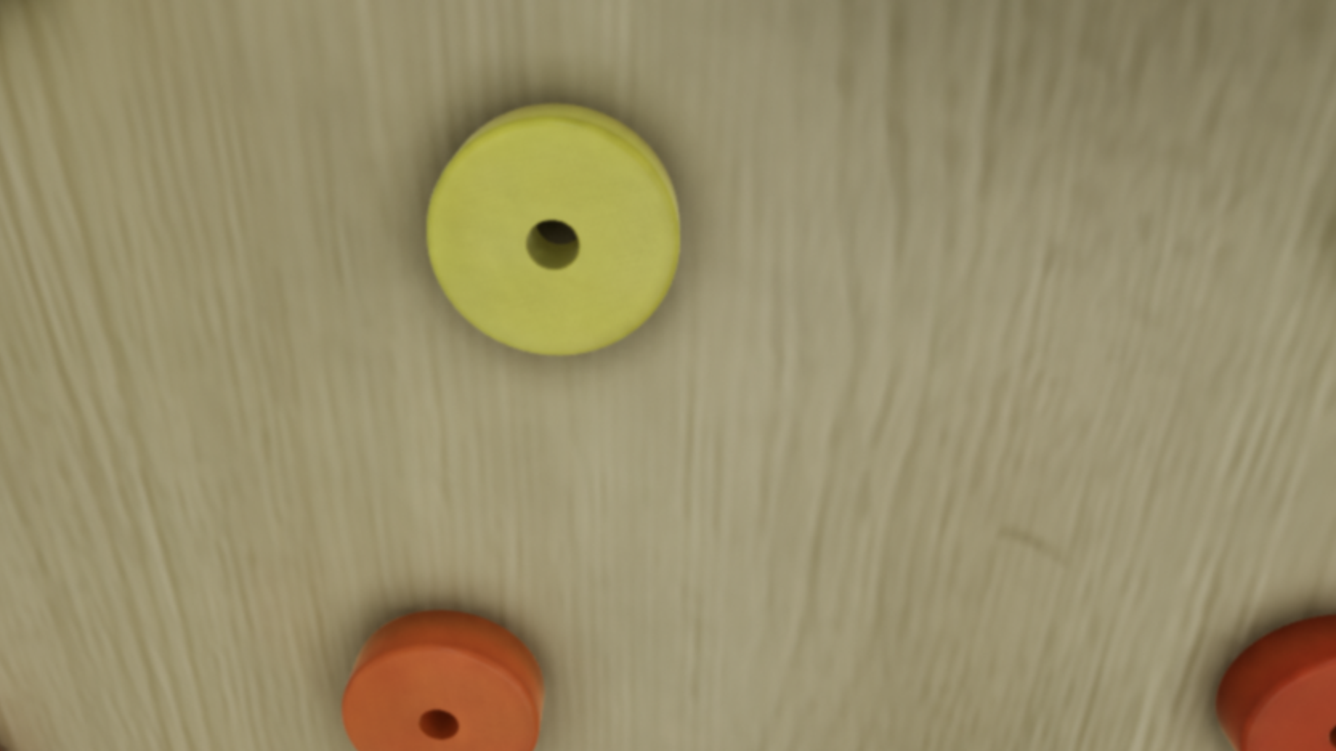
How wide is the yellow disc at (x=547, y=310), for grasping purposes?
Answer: 0.036 metres
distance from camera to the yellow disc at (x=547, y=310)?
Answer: 0.139 metres
